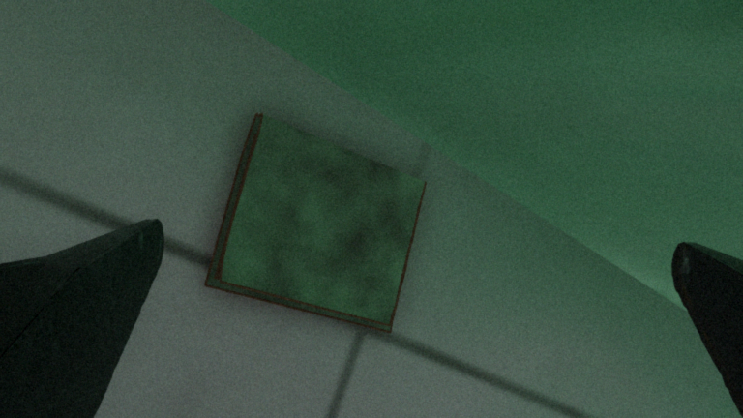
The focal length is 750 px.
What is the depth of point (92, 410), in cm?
9.7
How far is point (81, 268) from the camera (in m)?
0.09
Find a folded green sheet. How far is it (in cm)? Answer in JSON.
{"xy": [311, 213], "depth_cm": 22.3}
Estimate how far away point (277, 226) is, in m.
0.22
